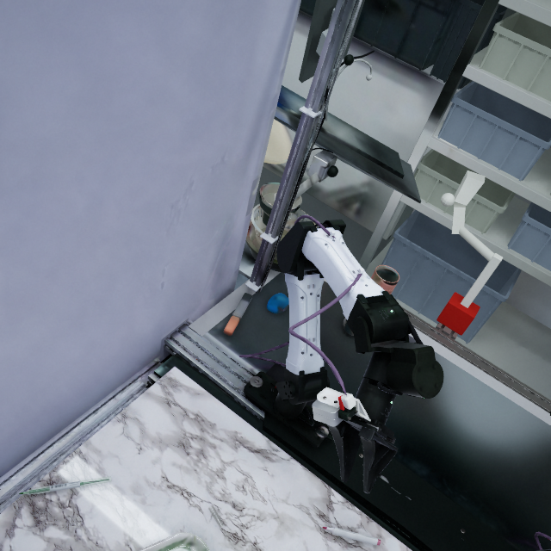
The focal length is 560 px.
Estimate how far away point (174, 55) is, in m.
0.777
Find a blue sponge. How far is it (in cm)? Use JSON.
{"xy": [279, 300], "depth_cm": 143.9}
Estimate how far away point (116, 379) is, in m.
1.184
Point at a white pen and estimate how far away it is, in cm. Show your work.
Position in the image: (350, 535)
Opposite edges: (322, 527), (380, 542)
Span in pixels = sqrt((380 - 322)^2 + (542 - 527)^2) = 60 px
Actual span: about 11.4 cm
Distance = focal length * actual span / span in pixels = 560 * 11.4 / 60 = 106.4 cm
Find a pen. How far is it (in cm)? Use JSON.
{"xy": [90, 482], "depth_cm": 99.1}
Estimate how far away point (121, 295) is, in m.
1.018
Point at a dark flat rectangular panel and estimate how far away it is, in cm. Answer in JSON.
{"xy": [359, 139], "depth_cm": 141.9}
